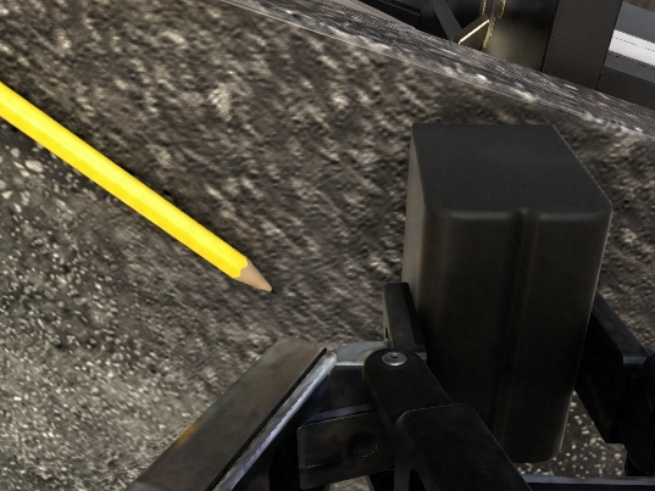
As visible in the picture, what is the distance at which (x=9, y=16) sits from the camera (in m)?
0.173

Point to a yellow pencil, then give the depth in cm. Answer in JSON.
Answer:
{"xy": [193, 238], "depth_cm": 19.5}

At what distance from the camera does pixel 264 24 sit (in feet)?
0.564

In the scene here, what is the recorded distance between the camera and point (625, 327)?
142 millimetres

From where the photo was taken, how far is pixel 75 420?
245 mm

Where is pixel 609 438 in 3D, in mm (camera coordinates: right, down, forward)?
(58, 40, 138)

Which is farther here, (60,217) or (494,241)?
(60,217)

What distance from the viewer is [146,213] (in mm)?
192

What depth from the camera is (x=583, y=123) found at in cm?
18.1

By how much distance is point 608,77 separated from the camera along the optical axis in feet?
1.153

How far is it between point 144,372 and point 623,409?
158 millimetres

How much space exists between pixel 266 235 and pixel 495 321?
0.271ft

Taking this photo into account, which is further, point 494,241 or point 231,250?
point 231,250

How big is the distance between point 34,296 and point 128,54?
89mm

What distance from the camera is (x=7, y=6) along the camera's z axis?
172 mm

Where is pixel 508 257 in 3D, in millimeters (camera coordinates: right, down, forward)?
(37, 3, 137)

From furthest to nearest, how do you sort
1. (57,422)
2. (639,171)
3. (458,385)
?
(57,422) > (639,171) > (458,385)

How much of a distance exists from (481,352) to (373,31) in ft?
0.303
